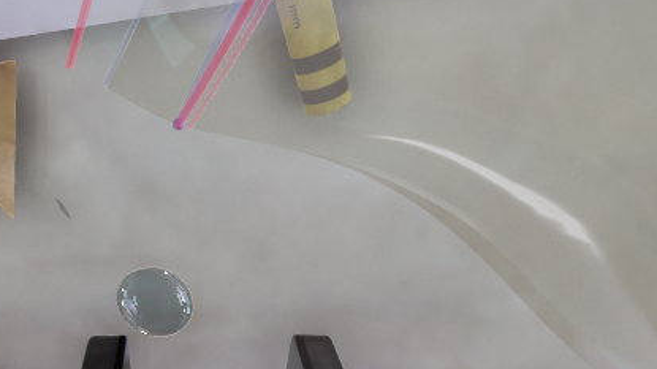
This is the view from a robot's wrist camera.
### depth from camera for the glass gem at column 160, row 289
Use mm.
around 95 millimeters

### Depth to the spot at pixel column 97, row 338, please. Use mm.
around 74 millimeters

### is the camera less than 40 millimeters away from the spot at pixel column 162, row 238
no

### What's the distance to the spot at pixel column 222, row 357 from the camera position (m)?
around 0.118 meters

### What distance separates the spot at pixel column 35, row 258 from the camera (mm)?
around 92 millimeters

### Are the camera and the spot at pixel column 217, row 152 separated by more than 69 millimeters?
yes

